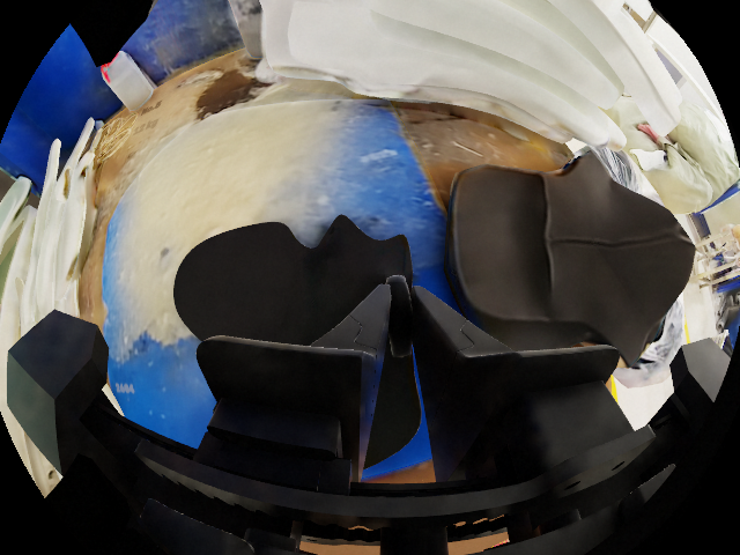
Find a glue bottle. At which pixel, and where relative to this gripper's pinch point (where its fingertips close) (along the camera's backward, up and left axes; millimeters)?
[131,91], offset (-81, 250, 322)

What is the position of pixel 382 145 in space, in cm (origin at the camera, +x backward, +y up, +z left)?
(-18.9, 10.1, -0.9)

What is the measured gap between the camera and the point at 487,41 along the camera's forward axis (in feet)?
0.364

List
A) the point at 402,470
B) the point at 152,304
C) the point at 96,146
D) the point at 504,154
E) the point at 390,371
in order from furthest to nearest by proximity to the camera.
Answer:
1. the point at 96,146
2. the point at 504,154
3. the point at 152,304
4. the point at 402,470
5. the point at 390,371

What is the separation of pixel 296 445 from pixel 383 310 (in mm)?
51

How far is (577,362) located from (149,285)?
246mm

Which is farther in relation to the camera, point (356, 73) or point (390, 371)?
point (356, 73)

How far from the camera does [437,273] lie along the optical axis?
0.165m

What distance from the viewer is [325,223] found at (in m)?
0.173

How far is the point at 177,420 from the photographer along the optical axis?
140mm

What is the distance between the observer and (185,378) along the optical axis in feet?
0.485

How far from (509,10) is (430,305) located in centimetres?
19.5

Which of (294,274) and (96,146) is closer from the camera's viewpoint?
(294,274)

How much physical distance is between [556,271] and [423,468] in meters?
0.146

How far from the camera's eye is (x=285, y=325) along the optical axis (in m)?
0.154

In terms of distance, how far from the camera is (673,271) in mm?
103

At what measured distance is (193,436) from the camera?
13.8 centimetres

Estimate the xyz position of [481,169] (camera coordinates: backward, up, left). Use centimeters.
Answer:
(-16.1, 7.2, -7.5)
